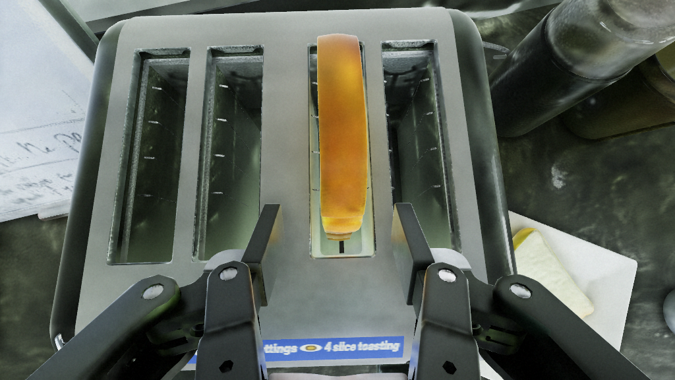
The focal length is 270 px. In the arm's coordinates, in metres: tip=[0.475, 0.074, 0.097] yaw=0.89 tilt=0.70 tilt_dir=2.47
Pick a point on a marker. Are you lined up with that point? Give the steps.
Marker: pixel (47, 214)
Where the gripper would land if it went straight down: (337, 221)
Offset right in the picture ≈ -0.356 m
Offset up in the picture ≈ 0.025 m
Picture right, in the arm's axes = (cos(yaw), sin(yaw)) = (cos(0.89), sin(0.89)) = (0.629, 0.777)
Picture up, in the arm's axes = (-sin(yaw), cos(yaw)) = (-0.777, 0.629)
Move = offset right × picture right + offset up × picture up = -0.356 × (0.629, 0.777) + 0.025 × (-0.777, 0.629) = (-0.243, -0.261) m
New position = tip + move = (0.475, 0.074) + (-0.243, -0.261) = (0.232, -0.187) m
Length of the move = √((-0.243)² + (-0.261)²) = 0.357 m
Lined up (within 0.02 m)? 0.357 ≥ 0.02, so no
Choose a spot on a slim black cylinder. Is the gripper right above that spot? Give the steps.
Slim black cylinder: pixel (542, 92)
Where the gripper would land if it went straight down: (337, 221)
Offset right in the picture ≈ 0.200 m
Offset up in the picture ≈ 0.134 m
Picture right, in the arm's axes = (cos(yaw), sin(yaw)) = (cos(0.89), sin(0.89)) = (0.629, 0.777)
Picture up, in the arm's axes = (-sin(yaw), cos(yaw)) = (-0.777, 0.629)
Move = offset right × picture right + offset up × picture up = 0.200 × (0.629, 0.777) + 0.134 × (-0.777, 0.629) = (0.022, 0.240) m
New position = tip + move = (0.475, 0.074) + (0.022, 0.240) = (0.497, 0.314) m
Length of the move = √(0.022² + 0.240²) = 0.241 m
Lined up (within 0.02 m)? 0.241 ≥ 0.02, so no
